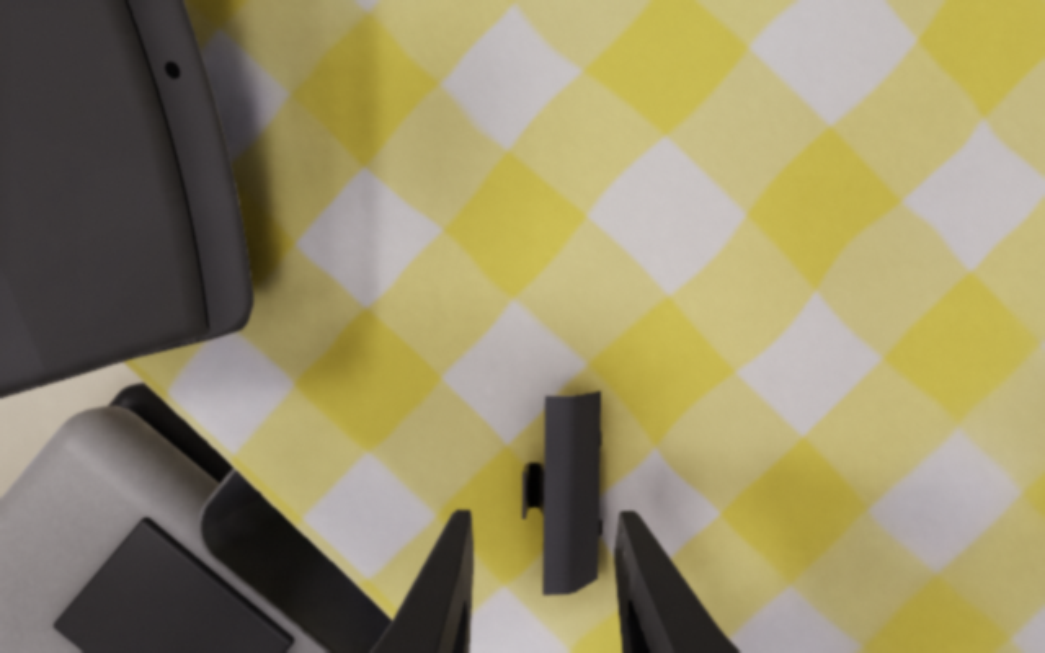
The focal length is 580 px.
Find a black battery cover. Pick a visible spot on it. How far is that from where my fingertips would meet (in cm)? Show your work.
Where the fingertips would meet: pixel (544, 530), depth ≈ 11.3 cm
Black battery cover: pixel (564, 446), depth ≈ 15.7 cm
Forward = object depth − fingertip depth = 15.7 − 11.3 = 4.4 cm
Right of the fingertips ≈ 0.7 cm
Down from the fingertips ≈ -0.7 cm
Straight-line distance = √(forward² + right² + down²) = √(4.4² + 0.7² + (-0.7)²) = 4.5 cm
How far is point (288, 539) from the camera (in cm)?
61.7
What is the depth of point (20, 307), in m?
0.112
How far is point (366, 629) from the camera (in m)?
0.590
